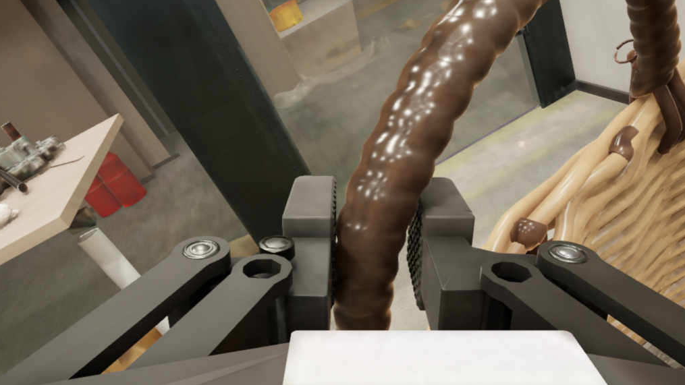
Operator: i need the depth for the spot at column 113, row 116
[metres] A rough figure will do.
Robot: 1.38 m.
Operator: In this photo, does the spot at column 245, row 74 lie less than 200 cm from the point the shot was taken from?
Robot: Yes.
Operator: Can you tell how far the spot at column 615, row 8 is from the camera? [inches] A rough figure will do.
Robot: 57 in.
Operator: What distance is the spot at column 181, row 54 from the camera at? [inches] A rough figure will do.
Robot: 54 in.
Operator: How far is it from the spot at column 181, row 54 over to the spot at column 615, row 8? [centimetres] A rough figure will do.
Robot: 129 cm.
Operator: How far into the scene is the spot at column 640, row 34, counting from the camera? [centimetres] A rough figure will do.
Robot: 13 cm.
